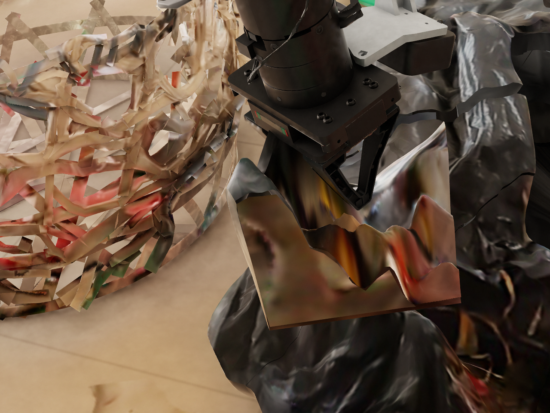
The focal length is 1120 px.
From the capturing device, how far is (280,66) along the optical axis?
0.669m

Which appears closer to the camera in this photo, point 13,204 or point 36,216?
point 36,216

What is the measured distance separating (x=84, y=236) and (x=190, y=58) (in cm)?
21.3

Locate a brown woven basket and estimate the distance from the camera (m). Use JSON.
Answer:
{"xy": [130, 57], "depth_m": 1.064}

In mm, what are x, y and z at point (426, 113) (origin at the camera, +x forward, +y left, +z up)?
(1028, -139, 85)

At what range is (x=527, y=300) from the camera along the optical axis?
0.935 meters

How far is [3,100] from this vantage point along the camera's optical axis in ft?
3.356

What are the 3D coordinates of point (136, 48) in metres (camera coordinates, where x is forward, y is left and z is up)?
(1.061, 0.131, 0.149)

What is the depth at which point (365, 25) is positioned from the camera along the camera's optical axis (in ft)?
2.357

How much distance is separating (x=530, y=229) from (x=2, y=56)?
77.5 centimetres

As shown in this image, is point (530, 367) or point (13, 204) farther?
point (13, 204)

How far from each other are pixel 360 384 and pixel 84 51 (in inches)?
33.27

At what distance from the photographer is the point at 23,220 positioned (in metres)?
1.115

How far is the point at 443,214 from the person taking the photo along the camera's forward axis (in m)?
0.748

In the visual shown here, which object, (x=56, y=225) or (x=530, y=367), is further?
(x=56, y=225)

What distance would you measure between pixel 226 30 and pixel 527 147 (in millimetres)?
397

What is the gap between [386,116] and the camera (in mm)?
691

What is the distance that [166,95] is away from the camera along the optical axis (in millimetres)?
1122
